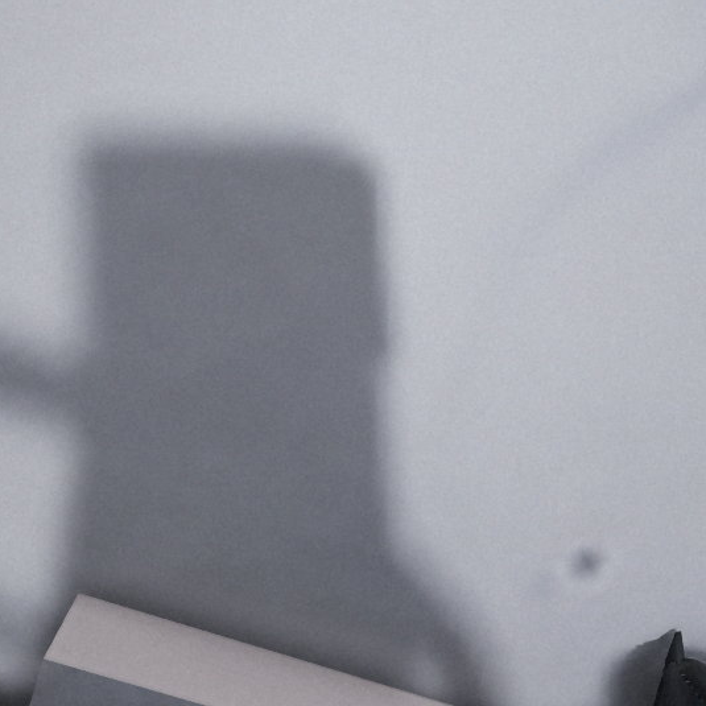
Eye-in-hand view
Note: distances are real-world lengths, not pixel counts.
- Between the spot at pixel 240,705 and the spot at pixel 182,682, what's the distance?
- I get 0.008 metres.
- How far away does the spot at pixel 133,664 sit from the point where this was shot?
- About 0.087 metres.
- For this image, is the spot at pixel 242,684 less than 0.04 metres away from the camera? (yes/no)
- no
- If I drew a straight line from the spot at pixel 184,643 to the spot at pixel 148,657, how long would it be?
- That's roughly 0.006 metres.
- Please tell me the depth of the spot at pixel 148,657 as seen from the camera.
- I'd say 0.088 metres.
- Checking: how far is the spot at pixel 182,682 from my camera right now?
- Its depth is about 0.087 metres.
